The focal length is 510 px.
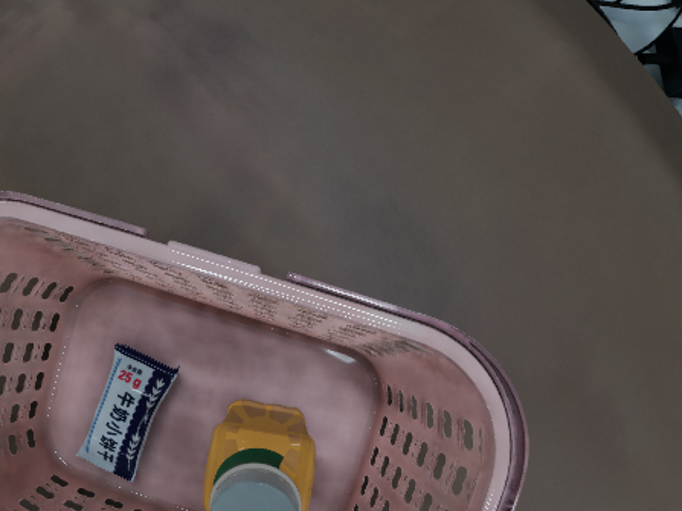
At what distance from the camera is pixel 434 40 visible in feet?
1.337

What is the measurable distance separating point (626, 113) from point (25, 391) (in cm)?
54.8

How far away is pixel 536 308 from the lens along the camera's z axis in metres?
0.387

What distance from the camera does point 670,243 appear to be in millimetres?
413

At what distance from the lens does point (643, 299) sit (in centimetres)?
40.1

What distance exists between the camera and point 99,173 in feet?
1.178

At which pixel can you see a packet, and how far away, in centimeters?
(119, 432), 31.1 centimeters

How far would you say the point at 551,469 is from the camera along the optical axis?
37.1 cm

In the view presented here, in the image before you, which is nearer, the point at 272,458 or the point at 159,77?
the point at 272,458

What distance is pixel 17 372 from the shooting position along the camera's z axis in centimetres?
27.9

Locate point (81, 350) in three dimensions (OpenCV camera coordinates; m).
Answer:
(-0.188, 0.067, 0.336)

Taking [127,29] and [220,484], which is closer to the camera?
[220,484]

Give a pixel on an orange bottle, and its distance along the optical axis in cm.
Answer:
[272,433], 24.9 cm

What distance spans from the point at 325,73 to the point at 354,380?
0.236m

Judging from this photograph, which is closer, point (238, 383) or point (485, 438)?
point (485, 438)

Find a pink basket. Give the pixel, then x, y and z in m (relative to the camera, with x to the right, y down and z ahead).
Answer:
(327, 360), at (-0.009, 0.074, 0.357)

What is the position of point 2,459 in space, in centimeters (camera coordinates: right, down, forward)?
(-21.7, 12.9, 26.1)

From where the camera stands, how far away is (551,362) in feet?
1.255

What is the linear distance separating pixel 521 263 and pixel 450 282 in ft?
0.204

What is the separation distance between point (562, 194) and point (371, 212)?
0.165 m
